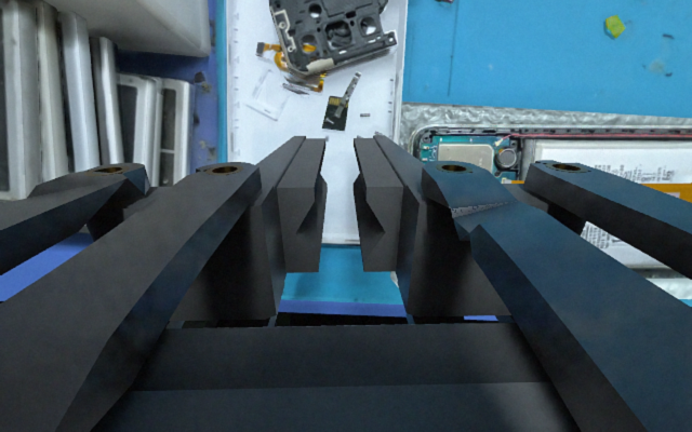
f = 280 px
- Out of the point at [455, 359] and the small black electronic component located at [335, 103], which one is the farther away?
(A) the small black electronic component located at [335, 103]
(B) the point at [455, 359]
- (A)
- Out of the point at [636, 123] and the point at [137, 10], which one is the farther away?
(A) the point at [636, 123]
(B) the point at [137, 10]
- (A)
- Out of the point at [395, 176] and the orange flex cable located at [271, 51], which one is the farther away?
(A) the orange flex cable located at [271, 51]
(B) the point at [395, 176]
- (A)
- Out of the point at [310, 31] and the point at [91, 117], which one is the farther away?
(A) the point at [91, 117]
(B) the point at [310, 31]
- (B)
